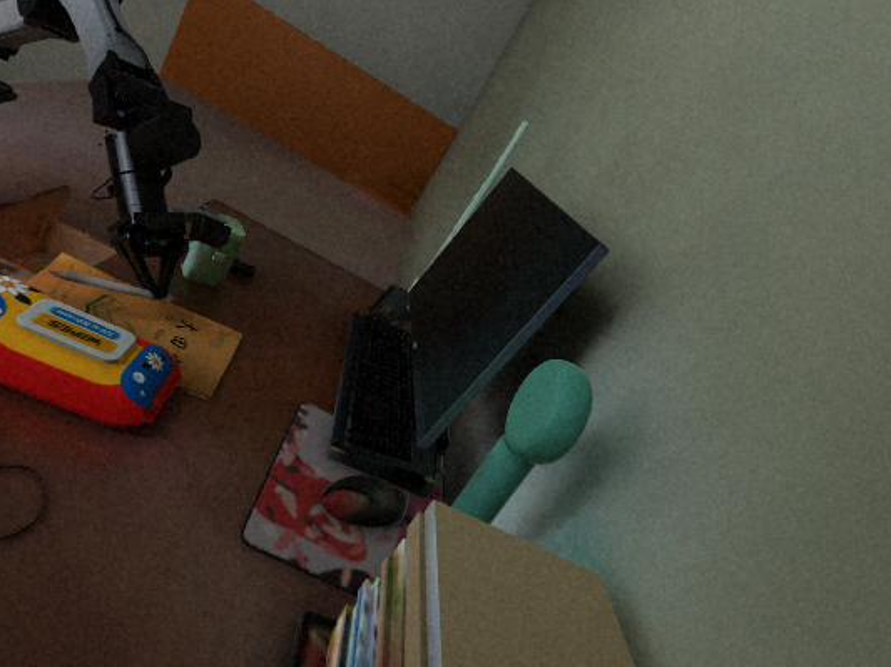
> Jaw opening for the black mouse at (353, 502)? A rough figure will do.
2 inches.
> What's the physical length of the black mouse at (353, 502)? A rough figure will do.
4 inches.
> Range to the white pen at (69, 276)? A rough figure will do.
27 inches.
> Find the distance between the wipes pack at (17, 335) and the camera. A rough figure will do.
22 inches.
